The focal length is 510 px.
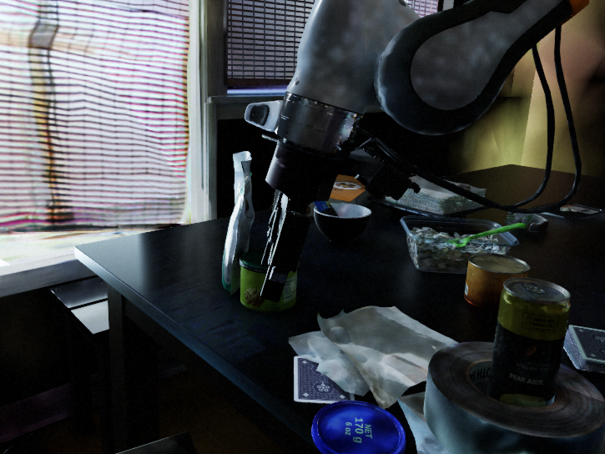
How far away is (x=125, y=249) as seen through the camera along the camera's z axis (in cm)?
94.5

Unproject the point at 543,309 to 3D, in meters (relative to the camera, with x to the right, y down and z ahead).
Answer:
(0.204, 0.069, 0.456)

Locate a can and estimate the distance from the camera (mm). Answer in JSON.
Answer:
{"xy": [536, 325], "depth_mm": 460}

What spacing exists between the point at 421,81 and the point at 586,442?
324 mm

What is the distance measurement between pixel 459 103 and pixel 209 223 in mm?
795

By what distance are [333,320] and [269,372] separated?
13.9cm

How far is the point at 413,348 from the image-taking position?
630 millimetres

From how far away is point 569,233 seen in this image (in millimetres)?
1198

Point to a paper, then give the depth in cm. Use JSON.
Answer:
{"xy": [404, 365], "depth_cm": 59.8}

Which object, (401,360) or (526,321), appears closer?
(526,321)

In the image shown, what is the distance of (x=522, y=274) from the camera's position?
2.504ft

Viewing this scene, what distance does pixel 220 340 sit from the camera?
25.60 inches

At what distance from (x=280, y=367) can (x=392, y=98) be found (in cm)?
33.1

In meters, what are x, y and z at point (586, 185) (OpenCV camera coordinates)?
(0.935, -0.140, 1.758)

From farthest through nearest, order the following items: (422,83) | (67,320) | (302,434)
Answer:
(67,320) > (302,434) > (422,83)

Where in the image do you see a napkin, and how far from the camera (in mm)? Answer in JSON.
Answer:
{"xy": [330, 365], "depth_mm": 584}

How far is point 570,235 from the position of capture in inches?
46.41

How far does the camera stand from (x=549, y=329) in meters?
0.460

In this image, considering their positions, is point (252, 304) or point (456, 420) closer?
point (456, 420)

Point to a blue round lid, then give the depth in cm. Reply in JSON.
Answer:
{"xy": [337, 429], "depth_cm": 49.5}

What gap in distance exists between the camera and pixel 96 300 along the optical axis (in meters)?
1.370
